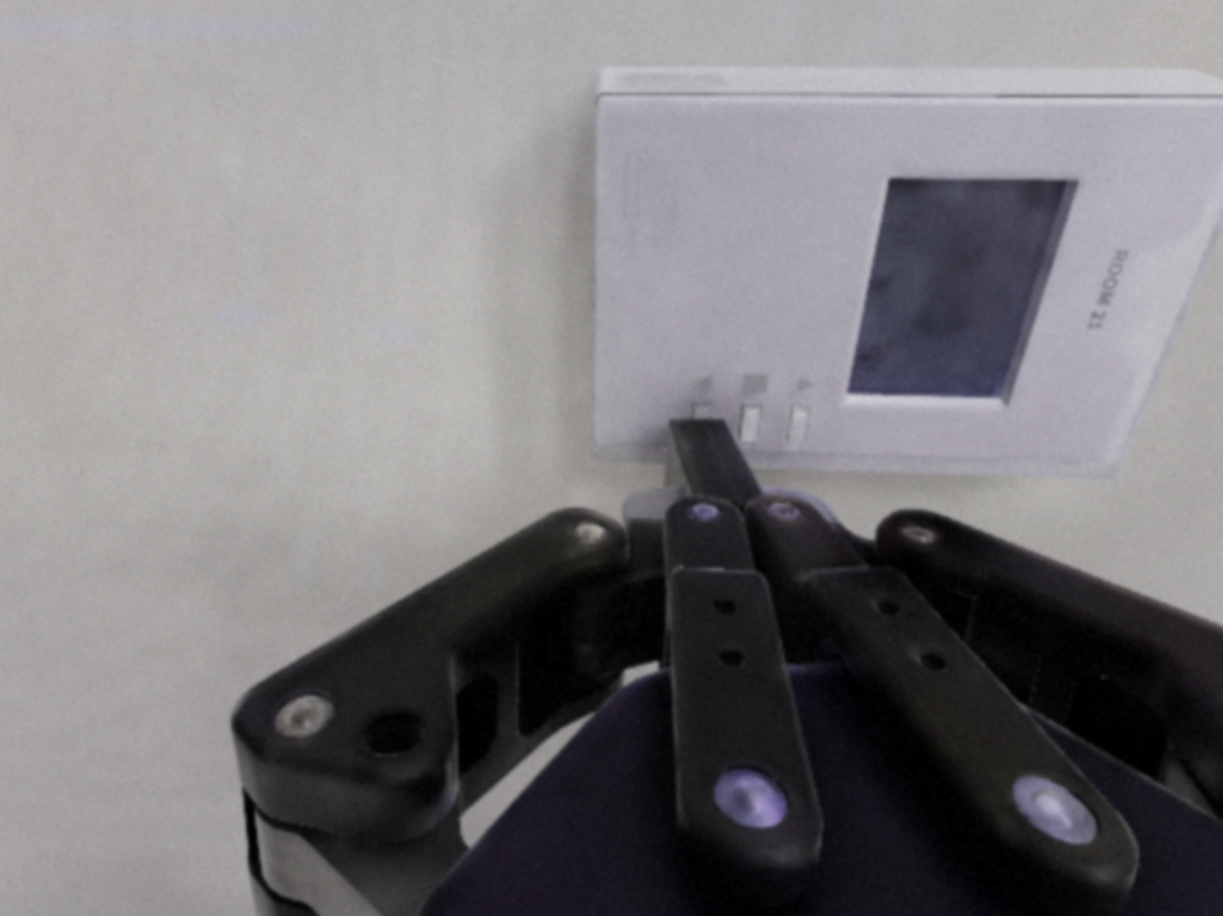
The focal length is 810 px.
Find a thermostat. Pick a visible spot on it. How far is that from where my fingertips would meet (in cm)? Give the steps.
Where the fingertips would meet: at (692, 462), depth ≈ 17.0 cm
Thermostat: at (1046, 249), depth ≈ 15.1 cm
Forward = object depth - fingertip depth = 15.1 - 17.0 = -1.9 cm
Right of the fingertips ≈ 6.3 cm
Down from the fingertips ≈ -4.2 cm
Straight-line distance = sqrt(forward^2 + right^2 + down^2) = sqrt((-1.9)^2 + 6.3^2 + (-4.2)^2) = 7.8 cm
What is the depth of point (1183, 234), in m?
0.145
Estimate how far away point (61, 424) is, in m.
0.217
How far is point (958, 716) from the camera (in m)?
0.078
